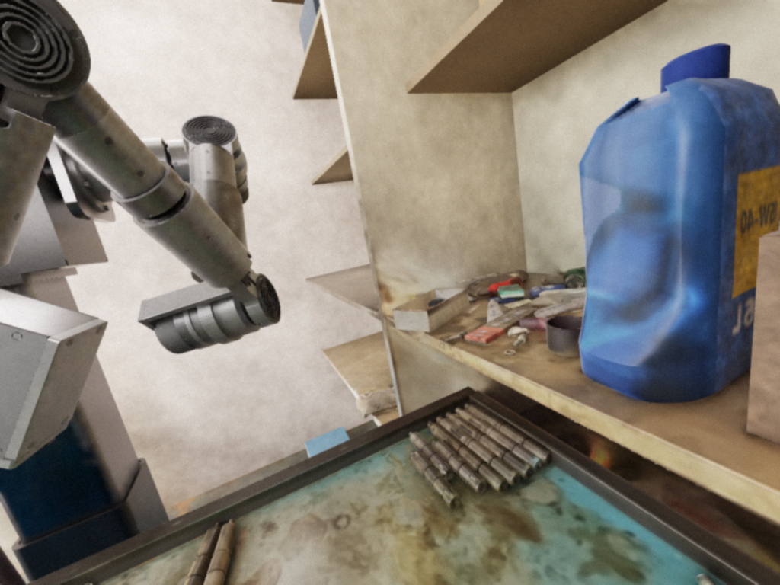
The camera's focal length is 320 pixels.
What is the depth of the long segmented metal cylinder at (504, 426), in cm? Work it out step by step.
Actual span ≈ 13.1 cm
Opposite edges: (472, 404), (551, 460)
Apparent span = sqrt((551 - 472)^2 + (460 - 404)^2) = 97 px
Depth = focal length * actual span / apparent span = 320 * 13.1 / 97 = 43.2 cm
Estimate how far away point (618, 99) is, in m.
0.601
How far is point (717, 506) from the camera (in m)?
0.595
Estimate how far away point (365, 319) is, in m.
1.870
